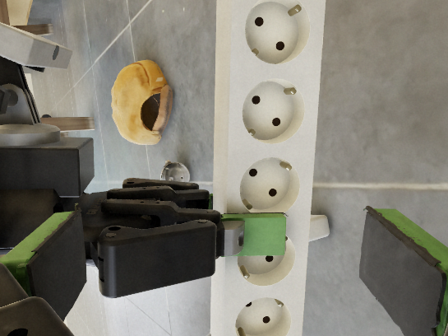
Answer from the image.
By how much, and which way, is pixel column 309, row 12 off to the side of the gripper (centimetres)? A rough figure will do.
right by 5

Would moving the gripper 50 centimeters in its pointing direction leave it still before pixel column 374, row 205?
No

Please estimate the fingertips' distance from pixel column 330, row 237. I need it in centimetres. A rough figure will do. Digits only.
38

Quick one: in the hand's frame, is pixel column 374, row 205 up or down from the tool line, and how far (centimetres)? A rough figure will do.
down by 9

